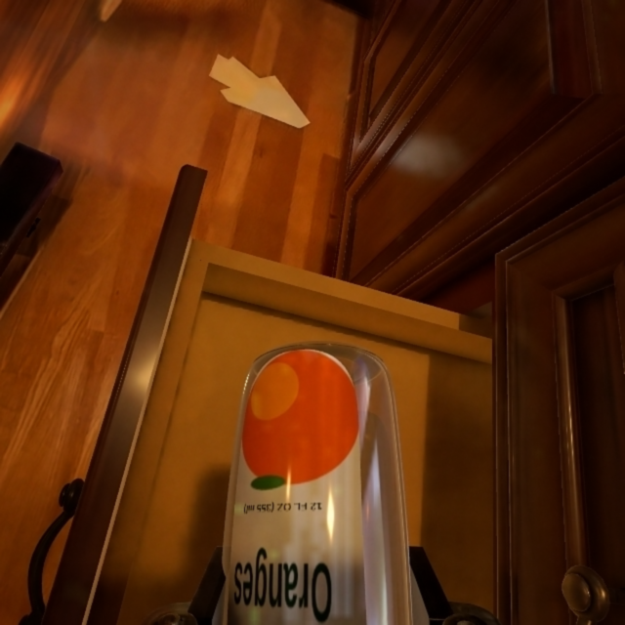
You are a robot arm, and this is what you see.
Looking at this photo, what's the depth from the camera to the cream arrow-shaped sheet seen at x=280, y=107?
Estimated at 1.020 m.
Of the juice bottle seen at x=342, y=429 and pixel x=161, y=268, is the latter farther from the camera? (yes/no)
Yes
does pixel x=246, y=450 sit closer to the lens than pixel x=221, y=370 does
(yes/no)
Yes
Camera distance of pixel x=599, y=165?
Roughly 0.278 m.
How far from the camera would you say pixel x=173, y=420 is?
I'd estimate 0.354 m.
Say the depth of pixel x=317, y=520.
Estimated at 0.122 m.
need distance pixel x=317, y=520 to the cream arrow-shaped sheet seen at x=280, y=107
Roughly 1.043 m in a straight line.
